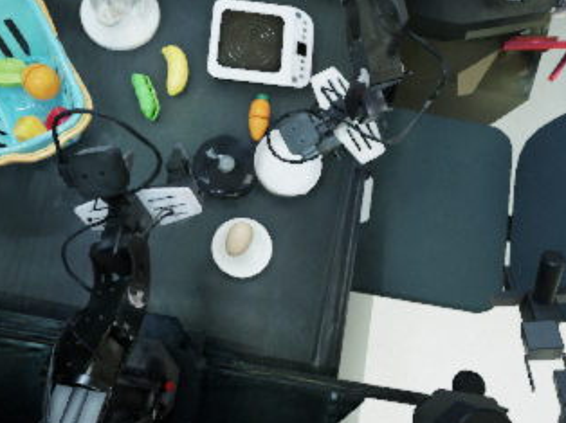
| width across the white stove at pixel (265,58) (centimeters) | 18 |
